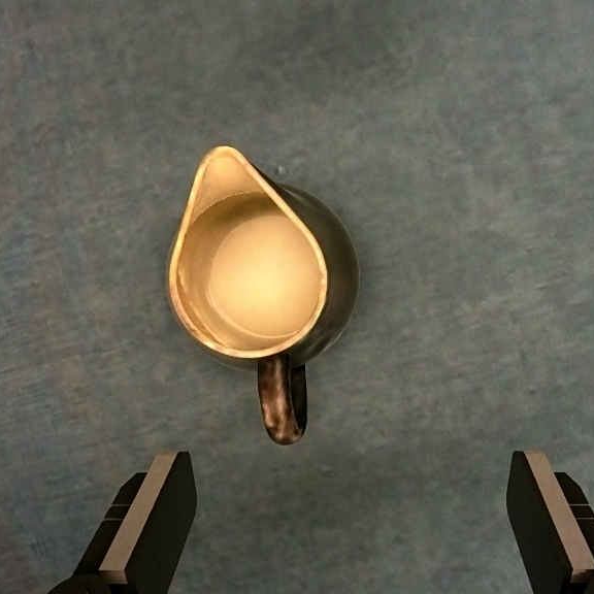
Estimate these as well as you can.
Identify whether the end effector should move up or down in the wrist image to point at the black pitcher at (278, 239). Up
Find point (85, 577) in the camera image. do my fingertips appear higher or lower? Higher
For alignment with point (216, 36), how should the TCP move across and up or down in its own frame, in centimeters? Left 7.1 cm, then up 11.3 cm
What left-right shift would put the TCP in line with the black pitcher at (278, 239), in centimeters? Left 3.9 cm
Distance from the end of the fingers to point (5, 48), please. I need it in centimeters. ~27.5 cm
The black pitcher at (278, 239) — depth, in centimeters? ~27.0 cm
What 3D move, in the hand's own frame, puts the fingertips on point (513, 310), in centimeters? Right 8.3 cm, then down 1.9 cm, then forward 13.4 cm
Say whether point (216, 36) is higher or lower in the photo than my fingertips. Higher
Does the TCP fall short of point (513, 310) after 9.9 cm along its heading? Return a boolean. True
